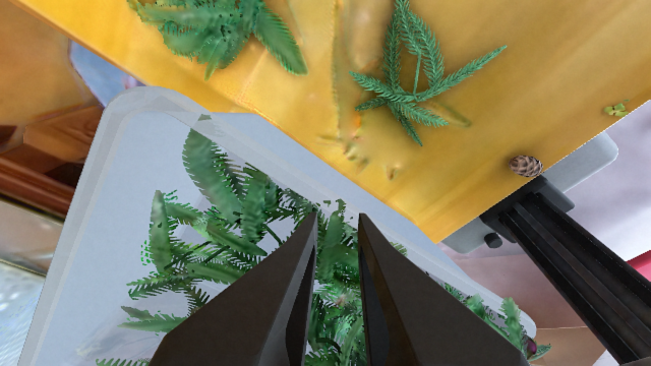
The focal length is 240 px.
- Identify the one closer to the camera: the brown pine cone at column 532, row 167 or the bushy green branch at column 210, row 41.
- The bushy green branch
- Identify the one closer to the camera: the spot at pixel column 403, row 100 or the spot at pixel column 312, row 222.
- The spot at pixel column 312, row 222
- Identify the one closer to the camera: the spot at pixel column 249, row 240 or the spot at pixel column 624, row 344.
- The spot at pixel column 249, row 240
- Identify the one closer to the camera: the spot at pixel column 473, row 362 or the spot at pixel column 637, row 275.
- The spot at pixel column 473, row 362
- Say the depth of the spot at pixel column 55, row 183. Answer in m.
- 0.327 m
